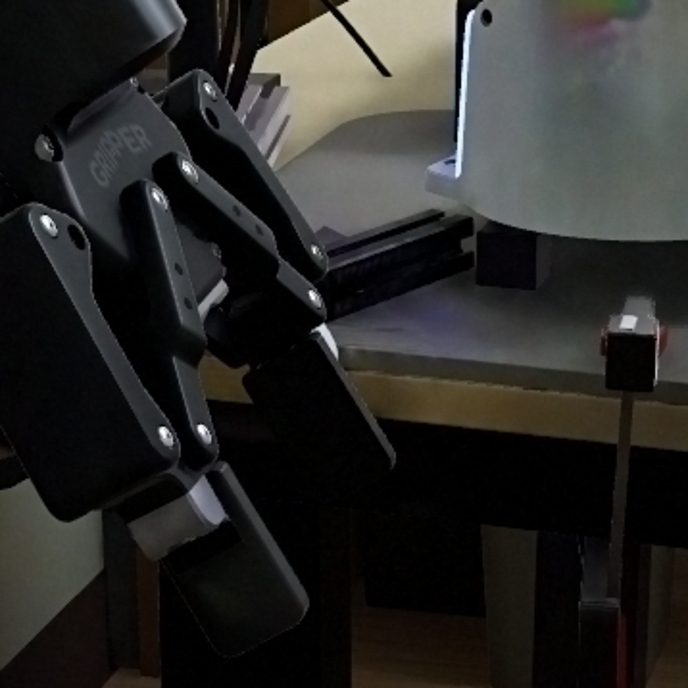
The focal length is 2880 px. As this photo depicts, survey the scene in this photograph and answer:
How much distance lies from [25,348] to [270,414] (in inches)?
5.04

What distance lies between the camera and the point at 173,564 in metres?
0.60

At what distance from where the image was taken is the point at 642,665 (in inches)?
81.96

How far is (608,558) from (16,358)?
2.195 feet

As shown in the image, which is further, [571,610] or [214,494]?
[571,610]

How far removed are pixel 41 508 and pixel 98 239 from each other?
6.637 ft

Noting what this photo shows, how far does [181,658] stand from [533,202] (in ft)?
0.92

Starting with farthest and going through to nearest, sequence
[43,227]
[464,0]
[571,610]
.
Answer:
[571,610]
[464,0]
[43,227]

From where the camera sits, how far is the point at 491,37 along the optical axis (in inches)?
49.72

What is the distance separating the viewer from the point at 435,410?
3.947 ft

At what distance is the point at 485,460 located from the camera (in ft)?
4.03

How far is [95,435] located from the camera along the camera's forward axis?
56.4 cm

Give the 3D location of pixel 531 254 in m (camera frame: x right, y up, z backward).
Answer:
(0.084, 0.040, -1.289)

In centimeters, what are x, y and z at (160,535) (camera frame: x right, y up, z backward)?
(-3.7, -3.9, -58.3)

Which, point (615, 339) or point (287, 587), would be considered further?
point (615, 339)

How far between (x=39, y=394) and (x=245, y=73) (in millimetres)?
169

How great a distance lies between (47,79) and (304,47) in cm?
128.4

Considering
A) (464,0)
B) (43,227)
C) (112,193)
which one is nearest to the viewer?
(43,227)

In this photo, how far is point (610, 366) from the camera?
1.14 meters

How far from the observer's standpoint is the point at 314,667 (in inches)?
52.05

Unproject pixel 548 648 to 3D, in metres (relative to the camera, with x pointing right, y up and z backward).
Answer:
(0.147, -0.218, -2.061)

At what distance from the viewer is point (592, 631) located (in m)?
1.16

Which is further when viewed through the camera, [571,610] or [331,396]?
[571,610]
